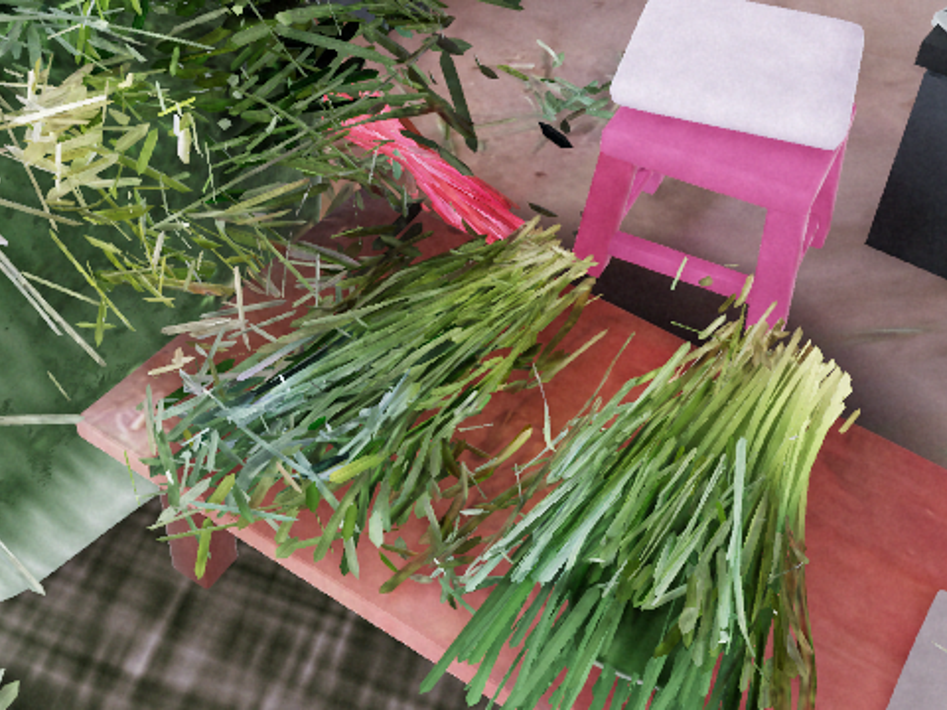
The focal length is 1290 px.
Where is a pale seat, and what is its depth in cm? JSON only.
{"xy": [750, 64], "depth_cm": 137.1}
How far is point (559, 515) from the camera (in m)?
0.849
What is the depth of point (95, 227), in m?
0.885
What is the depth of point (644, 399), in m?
0.921
